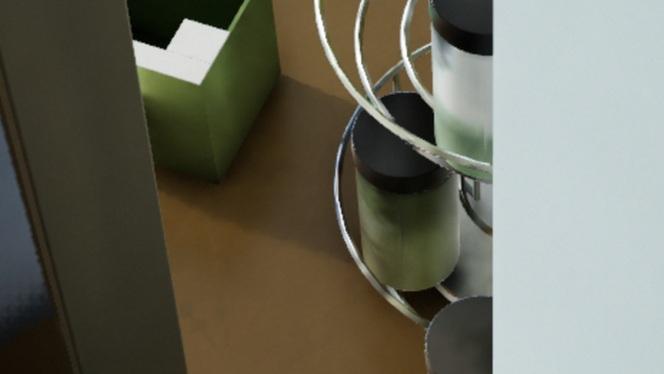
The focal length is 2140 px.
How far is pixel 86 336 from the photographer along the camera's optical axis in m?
0.753

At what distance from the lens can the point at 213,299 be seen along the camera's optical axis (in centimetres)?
94.5

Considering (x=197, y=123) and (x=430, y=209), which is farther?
(x=197, y=123)

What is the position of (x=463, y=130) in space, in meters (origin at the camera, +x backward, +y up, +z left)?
(-0.778, 0.020, -0.048)

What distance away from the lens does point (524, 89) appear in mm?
416

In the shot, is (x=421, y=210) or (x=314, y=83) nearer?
(x=421, y=210)

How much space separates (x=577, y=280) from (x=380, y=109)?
383 mm

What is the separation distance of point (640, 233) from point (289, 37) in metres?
0.632

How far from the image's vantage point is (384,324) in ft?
3.057

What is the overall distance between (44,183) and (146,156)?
40mm

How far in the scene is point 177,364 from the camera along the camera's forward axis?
2.669 feet

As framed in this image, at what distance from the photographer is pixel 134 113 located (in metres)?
0.669

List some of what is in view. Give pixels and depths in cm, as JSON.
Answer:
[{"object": "wire spice rack", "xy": [480, 257], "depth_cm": 94.2}]

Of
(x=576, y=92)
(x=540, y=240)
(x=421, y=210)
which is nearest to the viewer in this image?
(x=576, y=92)

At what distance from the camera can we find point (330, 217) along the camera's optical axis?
966 millimetres

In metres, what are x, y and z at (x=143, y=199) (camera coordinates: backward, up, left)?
(-0.710, -0.004, 0.062)

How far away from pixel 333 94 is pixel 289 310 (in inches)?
4.72

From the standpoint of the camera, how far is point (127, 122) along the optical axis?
67.0cm
